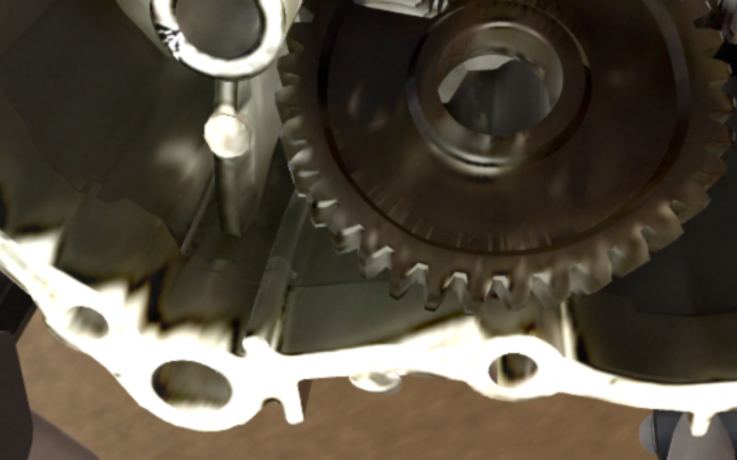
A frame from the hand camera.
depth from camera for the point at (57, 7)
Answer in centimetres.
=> Roughly 15.7 cm from the viewpoint.
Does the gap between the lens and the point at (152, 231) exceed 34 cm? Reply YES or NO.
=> NO.
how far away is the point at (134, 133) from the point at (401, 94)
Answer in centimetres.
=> Close to 5.0 cm.
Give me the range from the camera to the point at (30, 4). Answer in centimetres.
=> Its depth is about 15.0 cm.
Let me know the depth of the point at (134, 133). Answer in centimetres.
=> Its depth is about 16.0 cm.
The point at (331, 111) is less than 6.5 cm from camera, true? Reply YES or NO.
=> NO.
